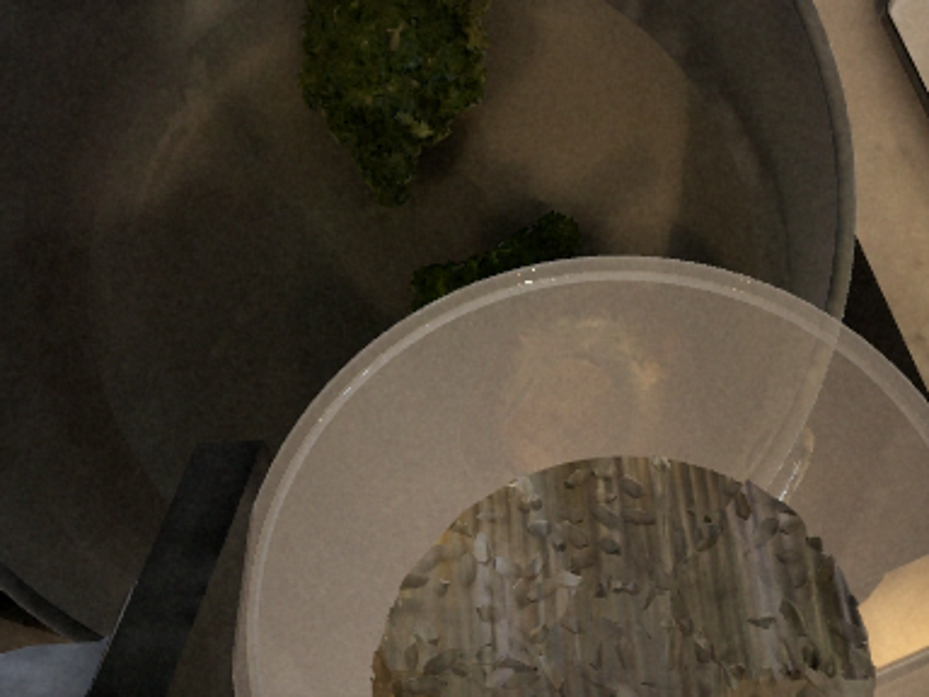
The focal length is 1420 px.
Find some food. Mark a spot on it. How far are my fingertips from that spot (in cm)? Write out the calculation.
Where the fingertips would meet: pixel (616, 482), depth ≈ 14.8 cm
Food: pixel (414, 59), depth ≈ 34.8 cm
Ahead = object depth - fingertip depth = 34.8 - 14.8 = 20.0 cm
Right of the fingertips ≈ -5.0 cm
Down from the fingertips ≈ -8.4 cm
Total distance = sqrt(ahead^2 + right^2 + down^2) = sqrt(20.0^2 + (-5.0)^2 + (-8.4)^2) = 22.3 cm
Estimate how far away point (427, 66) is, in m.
0.349
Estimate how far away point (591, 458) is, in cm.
17.7
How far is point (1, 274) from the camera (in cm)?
33.9
